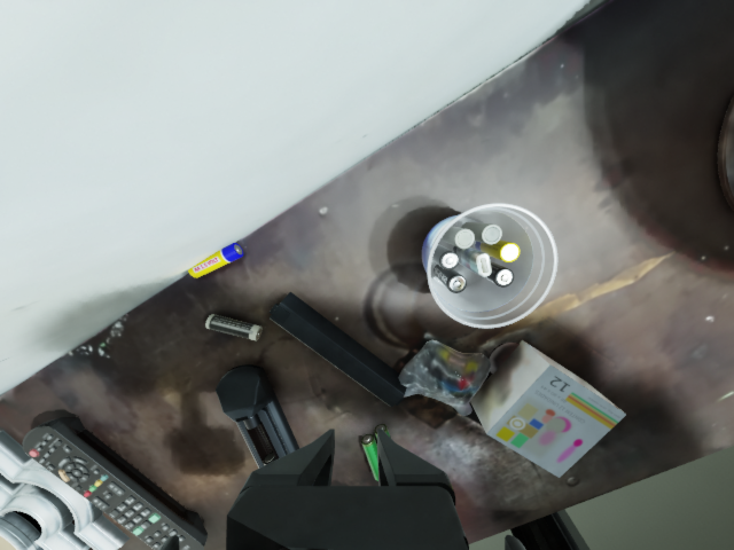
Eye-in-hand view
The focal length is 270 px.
The black remote control at x=153, y=524 and the spot at pixel x=349, y=211: which is further from the camera? -> the black remote control at x=153, y=524
Which one is more in the foreground, the spot at pixel x=459, y=510 or the white printed box at x=513, y=394? -> the white printed box at x=513, y=394
am i right that the spot at pixel x=266, y=458 is further from camera than the spot at pixel x=493, y=540 -> no
Is the spot at pixel x=358, y=460 nearer the camera than the black battery cover at x=340, y=344 is? -> no
Estimate the distance from the camera to the spot at pixel x=240, y=500. (Unit: centimeters) -> 8.4 cm
Guess how far the spot at pixel x=154, y=215 is from the lens. (Unit: centimeters) -> 10.6 cm
